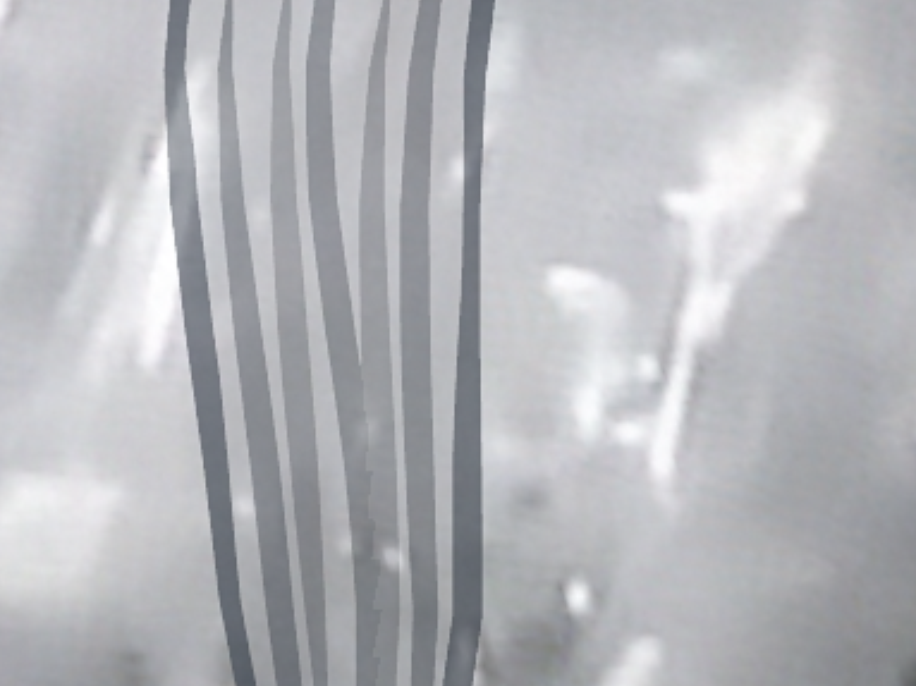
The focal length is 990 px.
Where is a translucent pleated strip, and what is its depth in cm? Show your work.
Pixel: (376, 469)
Opposite edges: (172, 219), (480, 240)
Span in pixels = sqrt((480 - 172)^2 + (240 - 219)^2) = 309 px
Physical span: about 3.1 cm
Depth = focal length * physical span / span in pixels = 990 * 3.1 / 309 = 9.9 cm
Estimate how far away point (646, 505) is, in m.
0.101
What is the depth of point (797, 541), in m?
0.101
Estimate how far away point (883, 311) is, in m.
0.101
